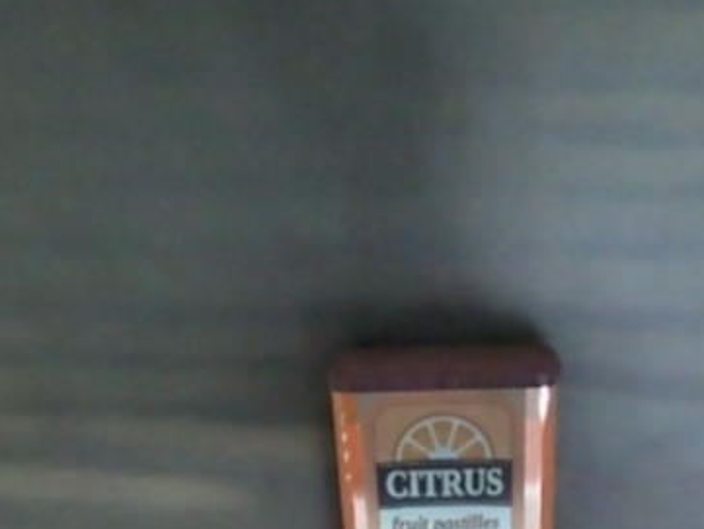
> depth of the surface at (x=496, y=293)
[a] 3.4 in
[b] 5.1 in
b
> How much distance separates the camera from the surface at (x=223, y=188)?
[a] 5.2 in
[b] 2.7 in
a
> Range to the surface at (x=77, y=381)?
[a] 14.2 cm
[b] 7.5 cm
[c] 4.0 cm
a
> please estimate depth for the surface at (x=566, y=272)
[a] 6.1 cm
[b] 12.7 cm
b
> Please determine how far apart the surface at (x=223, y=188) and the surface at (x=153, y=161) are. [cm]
1.2 cm
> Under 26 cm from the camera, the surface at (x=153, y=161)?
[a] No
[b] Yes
b
